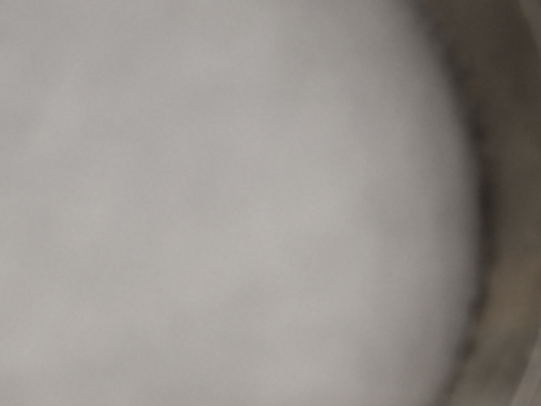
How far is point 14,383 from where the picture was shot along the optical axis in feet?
1.60

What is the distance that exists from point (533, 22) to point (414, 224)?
0.04 m

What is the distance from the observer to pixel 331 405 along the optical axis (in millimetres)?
488

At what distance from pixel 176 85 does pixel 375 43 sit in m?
0.04

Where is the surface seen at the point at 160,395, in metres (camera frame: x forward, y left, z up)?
(0.488, 0.020, -0.035)

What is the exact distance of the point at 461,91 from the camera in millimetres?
507

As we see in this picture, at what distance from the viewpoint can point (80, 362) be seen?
0.49 m

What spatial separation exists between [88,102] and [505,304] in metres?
0.09

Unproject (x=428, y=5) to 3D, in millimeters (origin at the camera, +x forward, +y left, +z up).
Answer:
(512, -30, 37)

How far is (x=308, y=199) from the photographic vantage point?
0.50 meters

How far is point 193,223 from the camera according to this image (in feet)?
1.64

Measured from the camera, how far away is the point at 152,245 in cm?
49.8

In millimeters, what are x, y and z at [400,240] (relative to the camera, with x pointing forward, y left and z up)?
(498, -24, -7)

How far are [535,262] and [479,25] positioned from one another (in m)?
0.05

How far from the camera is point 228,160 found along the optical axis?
503 millimetres

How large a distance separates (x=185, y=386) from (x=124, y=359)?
0.01 meters

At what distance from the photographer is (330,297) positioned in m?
0.49

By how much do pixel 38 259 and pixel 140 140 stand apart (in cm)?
2.9
